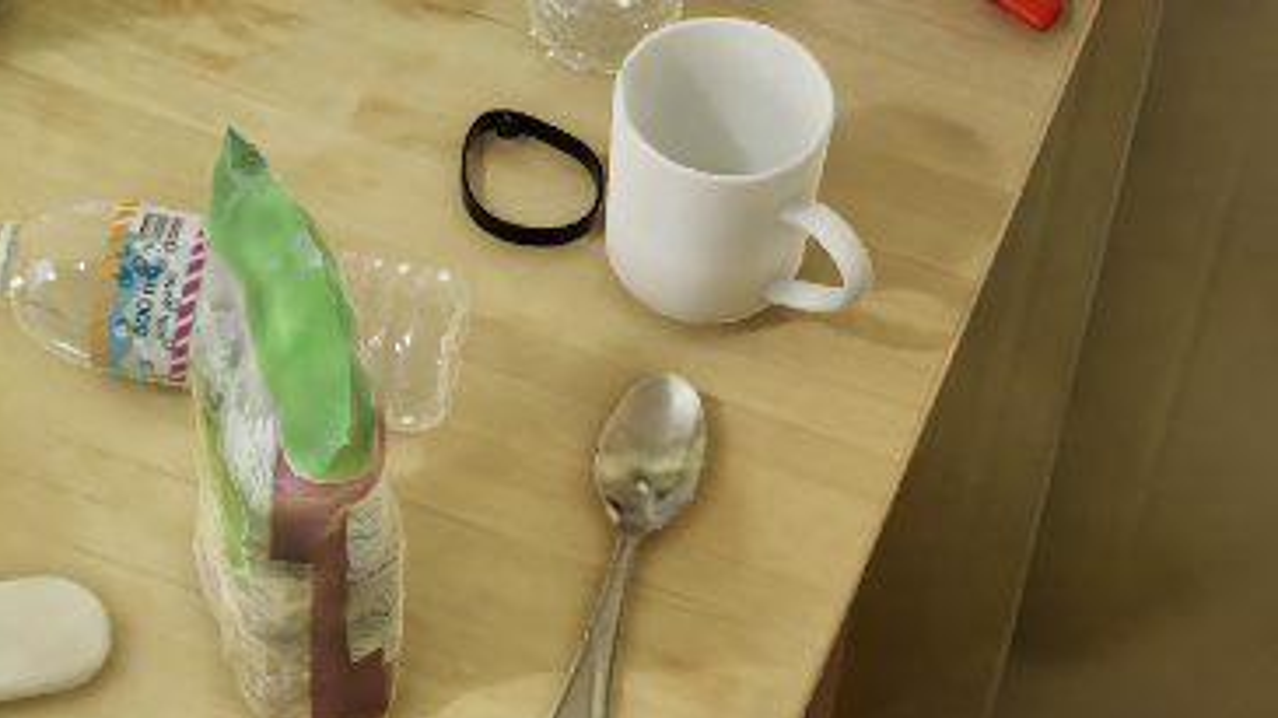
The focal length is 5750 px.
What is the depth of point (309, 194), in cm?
226.0
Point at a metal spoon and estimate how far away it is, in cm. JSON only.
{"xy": [639, 446], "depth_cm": 218.4}
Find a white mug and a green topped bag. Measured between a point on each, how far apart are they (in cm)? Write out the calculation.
White mug: pixel (730, 113), depth ≈ 222.3 cm
Green topped bag: pixel (271, 285), depth ≈ 198.8 cm
Offset in the image plane ≈ 19.9 cm
Depth offset = 222.3 - 198.8 = 23.5 cm
Total distance = sqrt(offset in the image plane^2 + depth offset^2) = sqrt(19.9^2 + 23.5^2) = 30.8 cm
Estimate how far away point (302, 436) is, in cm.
195.4
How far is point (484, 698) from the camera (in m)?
2.12
